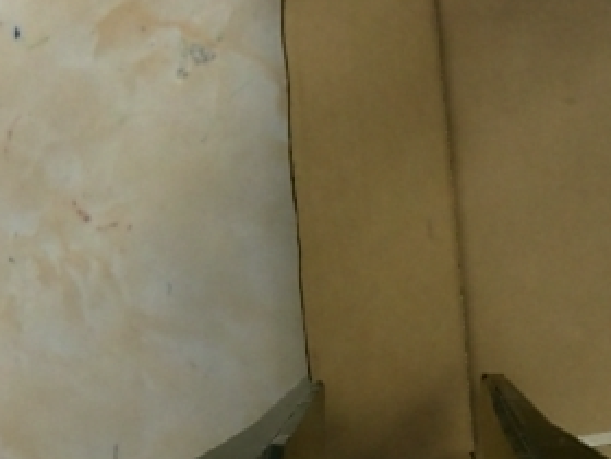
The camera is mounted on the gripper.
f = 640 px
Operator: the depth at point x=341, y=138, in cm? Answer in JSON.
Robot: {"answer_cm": 14.3}
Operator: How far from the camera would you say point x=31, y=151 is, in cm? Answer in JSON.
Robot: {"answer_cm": 18.1}
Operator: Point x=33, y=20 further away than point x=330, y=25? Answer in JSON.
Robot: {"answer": true}
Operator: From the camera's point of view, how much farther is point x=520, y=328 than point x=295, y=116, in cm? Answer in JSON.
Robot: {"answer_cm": 2.5}
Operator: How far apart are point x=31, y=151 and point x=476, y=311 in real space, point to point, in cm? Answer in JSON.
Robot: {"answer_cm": 13.8}
